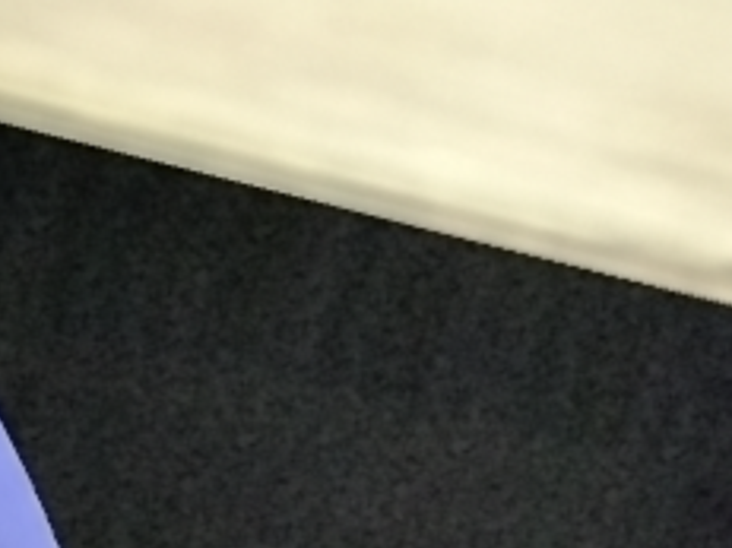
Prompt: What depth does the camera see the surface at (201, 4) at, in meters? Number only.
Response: 0.176

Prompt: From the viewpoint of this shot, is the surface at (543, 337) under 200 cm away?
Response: yes

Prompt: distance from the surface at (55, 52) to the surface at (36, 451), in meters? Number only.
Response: 0.956

